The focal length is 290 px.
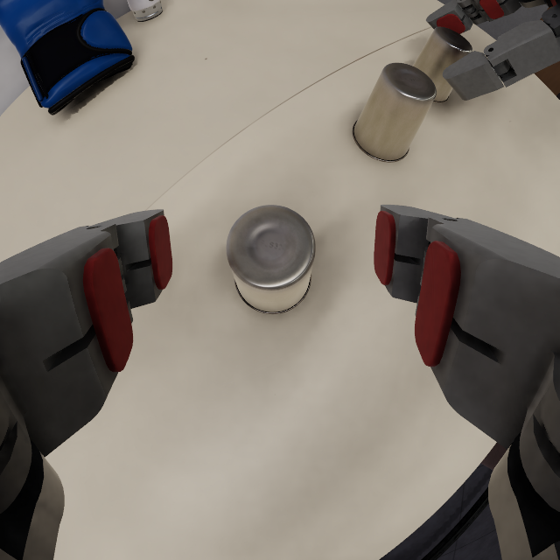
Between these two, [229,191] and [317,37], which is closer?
[229,191]

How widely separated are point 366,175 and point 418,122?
70 millimetres

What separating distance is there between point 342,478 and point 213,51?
477 mm

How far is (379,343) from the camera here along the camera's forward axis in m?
0.22

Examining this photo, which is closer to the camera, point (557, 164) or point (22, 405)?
point (22, 405)

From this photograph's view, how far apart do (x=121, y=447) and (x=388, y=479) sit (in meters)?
0.24

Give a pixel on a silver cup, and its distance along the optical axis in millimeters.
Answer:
(276,235), 149 millimeters

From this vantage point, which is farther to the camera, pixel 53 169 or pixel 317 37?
pixel 317 37

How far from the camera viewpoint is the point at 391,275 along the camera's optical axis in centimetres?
11.3

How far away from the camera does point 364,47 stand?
0.28 meters

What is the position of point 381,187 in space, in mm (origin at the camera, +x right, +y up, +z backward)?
(92, 84, -244)

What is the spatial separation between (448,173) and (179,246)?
0.27 metres

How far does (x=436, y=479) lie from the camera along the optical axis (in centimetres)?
19.7

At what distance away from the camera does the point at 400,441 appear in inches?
8.08

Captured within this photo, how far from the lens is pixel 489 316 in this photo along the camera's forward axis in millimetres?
46

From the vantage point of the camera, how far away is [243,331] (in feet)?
0.72

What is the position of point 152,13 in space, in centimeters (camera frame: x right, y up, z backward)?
(-20.1, 42.1, -29.0)

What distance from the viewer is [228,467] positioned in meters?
0.20
